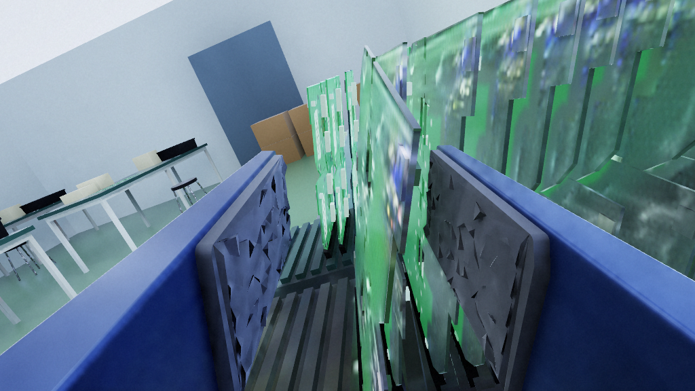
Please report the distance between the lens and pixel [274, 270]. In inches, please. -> approximately 2.8 in
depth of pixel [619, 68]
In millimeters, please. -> approximately 114 mm
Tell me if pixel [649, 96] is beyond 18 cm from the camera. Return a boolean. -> false
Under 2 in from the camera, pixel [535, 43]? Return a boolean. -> false
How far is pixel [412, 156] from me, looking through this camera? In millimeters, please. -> approximately 60 mm
